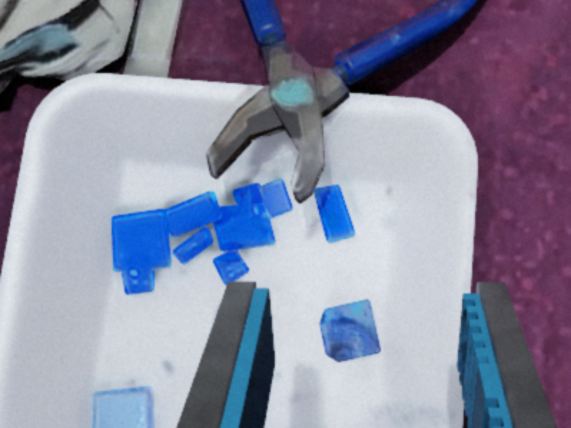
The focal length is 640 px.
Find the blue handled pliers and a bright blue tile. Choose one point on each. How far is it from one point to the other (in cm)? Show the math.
Blue handled pliers: pixel (288, 103), depth ≈ 21.6 cm
Bright blue tile: pixel (149, 239), depth ≈ 23.1 cm
Gap across the image ≈ 7.1 cm
Depth gap = 23.1 - 21.6 = 1.5 cm
Straight-line distance = sqrt(gap across the image^2 + depth gap^2) = sqrt(7.1^2 + 1.5^2) = 7.3 cm
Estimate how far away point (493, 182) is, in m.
0.242
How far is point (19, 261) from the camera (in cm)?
21.6
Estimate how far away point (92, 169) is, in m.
0.233
